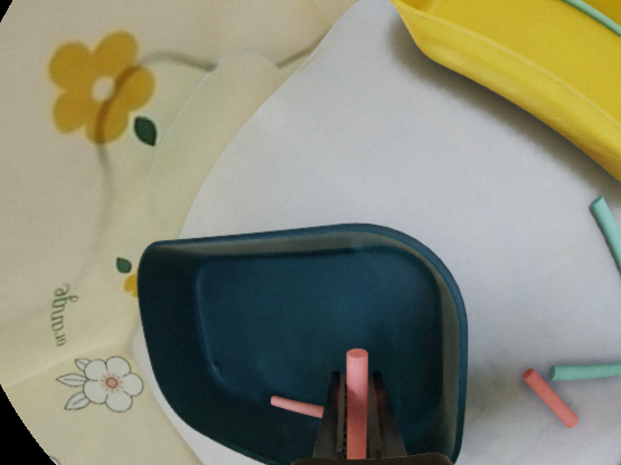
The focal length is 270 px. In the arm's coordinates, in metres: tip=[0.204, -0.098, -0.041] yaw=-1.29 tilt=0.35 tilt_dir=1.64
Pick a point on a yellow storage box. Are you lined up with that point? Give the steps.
Yellow storage box: at (482, 12)
Where the gripper would land: (384, 347)
Error right in the picture ≈ 0.088 m
Error up in the picture ≈ 0.244 m
Picture right, in the arm's axes = (cos(yaw), sin(yaw)) = (cos(-1.29), sin(-1.29)) = (0.277, -0.961)
Picture up, in the arm's axes = (-sin(yaw), cos(yaw)) = (0.961, 0.277)
Move = error right × picture right + error up × picture up = 0.088 × (0.277, -0.961) + 0.244 × (0.961, 0.277) = (0.259, -0.017) m
Target = tip + move = (0.204, -0.098) + (0.259, -0.017) = (0.463, -0.115) m
Length of the move = √(0.259² + (-0.017)²) = 0.260 m
Lined up (within 0.02 m)? 0.260 ≥ 0.02, so no
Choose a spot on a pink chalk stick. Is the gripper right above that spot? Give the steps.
Pink chalk stick: at (540, 386)
Where the gripper would land: (384, 347)
Error right in the picture ≈ 0.111 m
Error up in the picture ≈ -0.028 m
Picture right, in the arm's axes = (cos(yaw), sin(yaw)) = (cos(-1.29), sin(-1.29)) = (0.277, -0.961)
Picture up, in the arm's axes = (-sin(yaw), cos(yaw)) = (0.961, 0.277)
Move = error right × picture right + error up × picture up = 0.111 × (0.277, -0.961) + (-0.028) × (0.961, 0.277) = (0.004, -0.114) m
Target = tip + move = (0.204, -0.098) + (0.004, -0.114) = (0.208, -0.212) m
Length of the move = √(0.004² + (-0.114)²) = 0.114 m
Lined up (within 0.02 m)? 0.114 ≥ 0.02, so no
